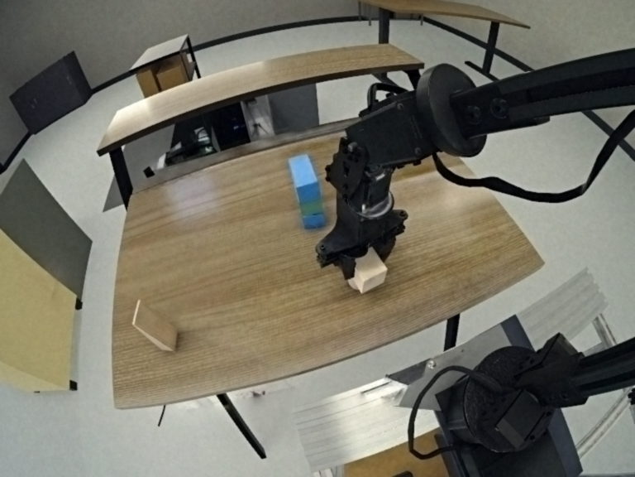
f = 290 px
**Question:** What does the blue rectangular block at (301, 171) measure across (m)? Just the number.
**Answer:** 0.03

**Question:** Determine the distance from the blue rectangular block at (301, 171) to the blue block at (314, 219). Give it in m. Just the number.
**Answer:** 0.07

